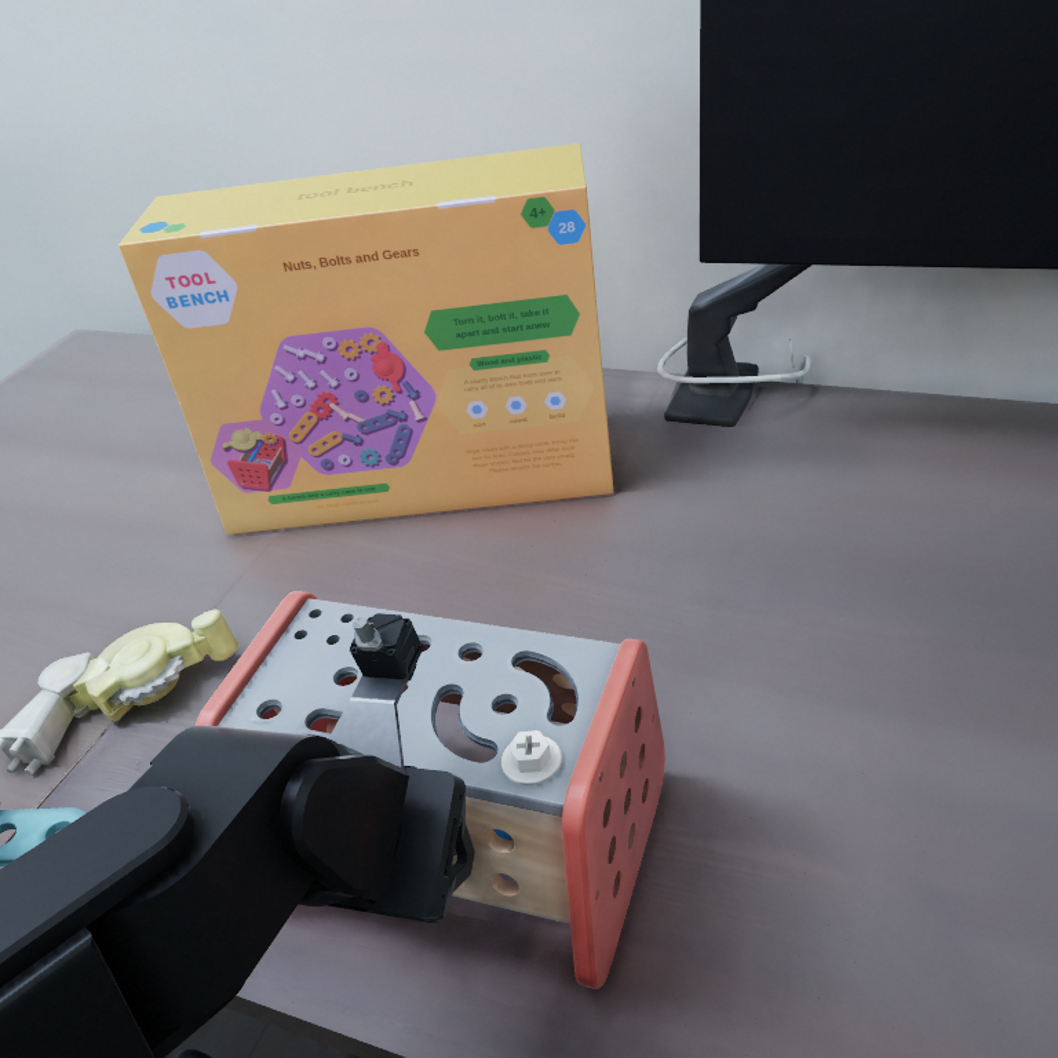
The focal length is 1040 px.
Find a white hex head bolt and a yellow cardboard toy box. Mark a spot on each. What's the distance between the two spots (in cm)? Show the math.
White hex head bolt: at (529, 756), depth ≈ 54.9 cm
Yellow cardboard toy box: at (484, 375), depth ≈ 92.7 cm
Gap across the image ≈ 26.0 cm
Depth gap = 92.7 - 54.9 = 37.8 cm
Distance = √(gap across the image² + depth gap²) = √(26.0² + 37.8²) = 45.9 cm
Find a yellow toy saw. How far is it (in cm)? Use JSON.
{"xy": [138, 660], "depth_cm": 83.4}
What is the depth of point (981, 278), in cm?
101.4
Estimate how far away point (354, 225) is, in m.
0.840
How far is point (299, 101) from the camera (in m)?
1.179
